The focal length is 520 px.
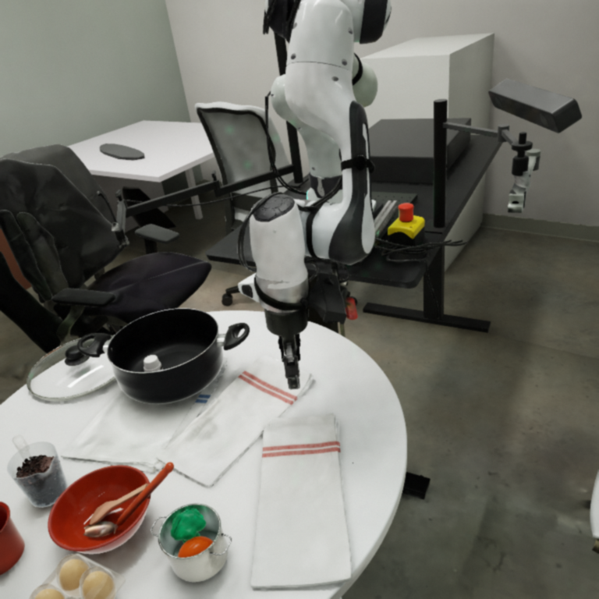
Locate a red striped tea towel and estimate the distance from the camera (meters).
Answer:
[303, 538], 0.807 meters

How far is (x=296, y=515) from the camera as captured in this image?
84.3 centimetres

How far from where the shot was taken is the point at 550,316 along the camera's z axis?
240.8cm

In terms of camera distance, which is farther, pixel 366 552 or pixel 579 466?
pixel 579 466

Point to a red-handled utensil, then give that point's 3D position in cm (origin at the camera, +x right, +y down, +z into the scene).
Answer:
(93, 531), at (-33.8, 38.1, 86.2)

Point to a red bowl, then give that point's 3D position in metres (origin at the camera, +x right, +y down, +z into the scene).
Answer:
[83,501], at (-0.369, 0.345, 0.895)

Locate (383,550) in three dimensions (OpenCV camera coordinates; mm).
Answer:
(245, 732, 1530)

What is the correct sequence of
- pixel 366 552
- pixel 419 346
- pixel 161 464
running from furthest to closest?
1. pixel 419 346
2. pixel 161 464
3. pixel 366 552

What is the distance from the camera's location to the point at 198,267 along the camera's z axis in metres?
2.223

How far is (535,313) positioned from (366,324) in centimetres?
78.0

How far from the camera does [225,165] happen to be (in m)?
2.449

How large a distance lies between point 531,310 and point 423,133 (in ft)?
3.571

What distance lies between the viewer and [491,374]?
6.945 feet

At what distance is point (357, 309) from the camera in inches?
103.80

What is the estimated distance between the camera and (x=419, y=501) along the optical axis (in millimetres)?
1654

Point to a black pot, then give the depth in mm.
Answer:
(193, 368), 1075 mm

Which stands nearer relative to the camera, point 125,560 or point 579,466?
point 125,560

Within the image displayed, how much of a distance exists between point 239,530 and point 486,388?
57.92 inches

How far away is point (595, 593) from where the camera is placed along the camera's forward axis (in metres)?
1.365

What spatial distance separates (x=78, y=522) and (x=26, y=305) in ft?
4.452

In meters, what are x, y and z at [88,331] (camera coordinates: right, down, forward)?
(-0.869, 0.130, 2.159)
